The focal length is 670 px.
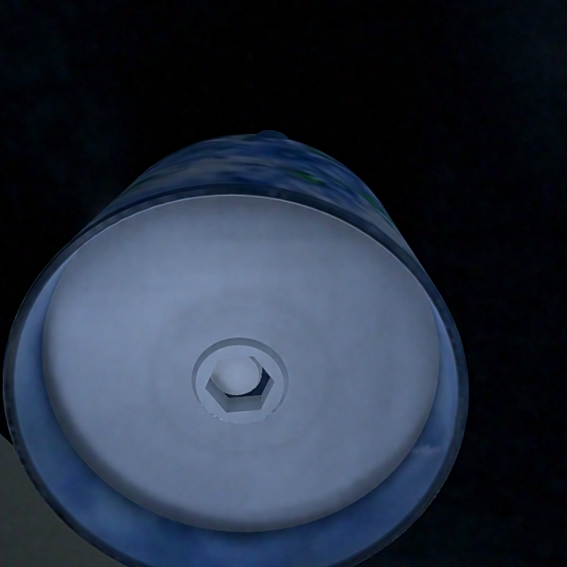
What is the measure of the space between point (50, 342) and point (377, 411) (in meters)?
0.07

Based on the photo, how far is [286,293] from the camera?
134 millimetres

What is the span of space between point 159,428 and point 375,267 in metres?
0.06

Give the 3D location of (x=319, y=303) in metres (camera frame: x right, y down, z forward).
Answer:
(0.007, 0.004, 0.135)

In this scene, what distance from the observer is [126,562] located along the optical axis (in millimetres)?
140

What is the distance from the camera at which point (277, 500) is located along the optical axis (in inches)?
6.02

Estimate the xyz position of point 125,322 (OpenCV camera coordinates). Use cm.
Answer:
(-3.2, 0.8, 13.7)

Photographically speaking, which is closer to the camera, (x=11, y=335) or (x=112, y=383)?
(x=11, y=335)

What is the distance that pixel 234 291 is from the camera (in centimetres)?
13.4

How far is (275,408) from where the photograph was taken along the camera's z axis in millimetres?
140

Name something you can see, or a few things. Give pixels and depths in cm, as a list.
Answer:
- blue patterned cup [81,508]: 14.1 cm

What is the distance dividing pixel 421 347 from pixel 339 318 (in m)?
0.02

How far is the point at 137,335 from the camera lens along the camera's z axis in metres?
0.14

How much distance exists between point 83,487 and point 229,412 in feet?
0.12

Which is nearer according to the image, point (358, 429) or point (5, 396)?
point (5, 396)

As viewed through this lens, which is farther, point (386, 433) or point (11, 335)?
point (386, 433)

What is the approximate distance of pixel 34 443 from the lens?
0.13 meters

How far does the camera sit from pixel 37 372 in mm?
138
